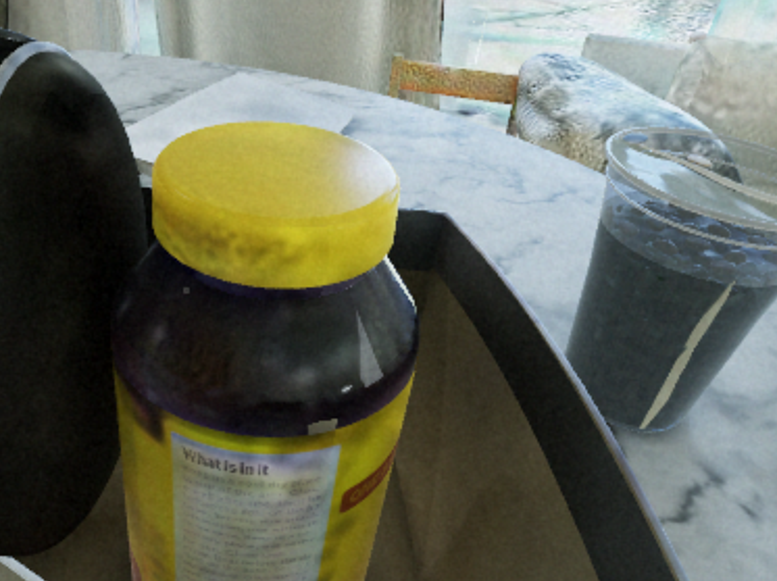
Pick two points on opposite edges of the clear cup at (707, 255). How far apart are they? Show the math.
Real size: about 13.7 cm
Edges: (675, 426), (730, 135)
Size in pixels = sqrt((730 - 675)^2 + (426 - 135)^2) = 296 px
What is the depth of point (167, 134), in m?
0.554
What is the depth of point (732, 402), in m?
0.355
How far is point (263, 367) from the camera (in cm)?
14.4
